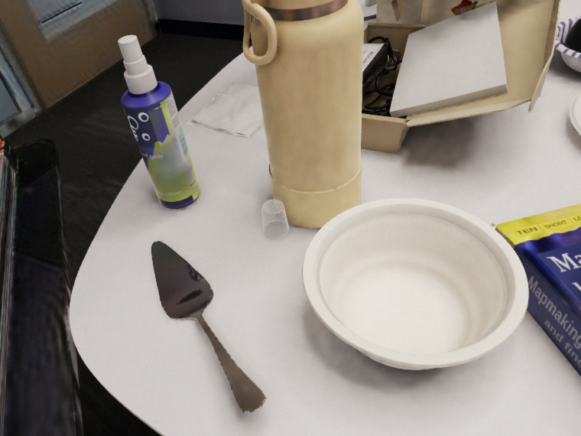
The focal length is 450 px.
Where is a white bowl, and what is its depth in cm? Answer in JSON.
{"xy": [393, 253], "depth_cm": 40.4}
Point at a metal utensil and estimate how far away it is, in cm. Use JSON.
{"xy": [185, 300], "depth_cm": 41.8}
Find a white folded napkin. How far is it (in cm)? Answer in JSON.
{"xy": [226, 111], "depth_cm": 65.2}
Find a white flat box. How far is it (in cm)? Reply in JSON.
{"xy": [436, 50], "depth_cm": 57.5}
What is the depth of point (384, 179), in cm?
49.9
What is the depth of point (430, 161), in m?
0.507
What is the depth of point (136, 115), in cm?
43.3
